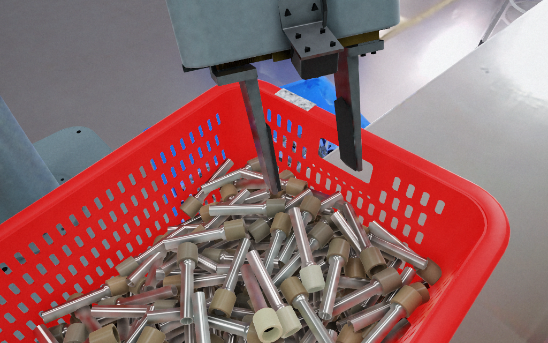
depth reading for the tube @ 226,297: 41.7 centimetres
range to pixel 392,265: 46.7 centimetres
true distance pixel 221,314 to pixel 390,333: 16.2 centimetres
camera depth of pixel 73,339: 41.6 centimetres
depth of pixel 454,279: 34.9 centimetres
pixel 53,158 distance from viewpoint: 116.9 centimetres
